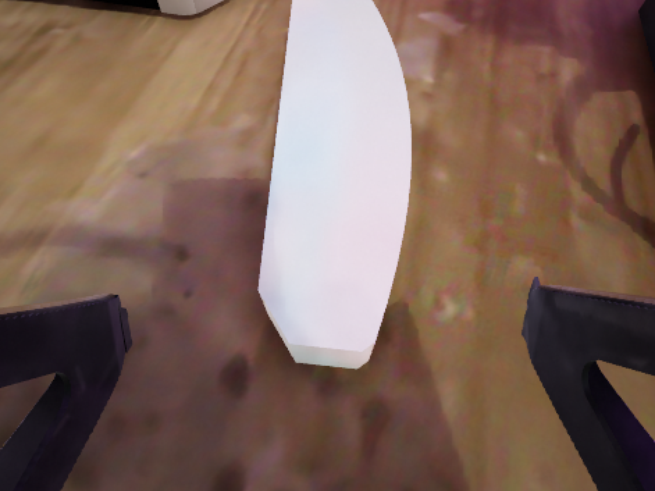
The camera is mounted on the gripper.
**I need to know which is nearer the camera, the surface at (116, 337) or the surface at (323, 25).**
The surface at (116, 337).

**Could you figure out which of the surface at (153, 427) and the surface at (17, 148) is farther away?**
The surface at (17, 148).

**Identify the one closer to the camera: the surface at (281, 255) or the surface at (159, 124).**
The surface at (281, 255).

**Checking: how far is the surface at (506, 188) from my camera right now? A rough figure will do. Say it as you would aloud.**
Seven inches.

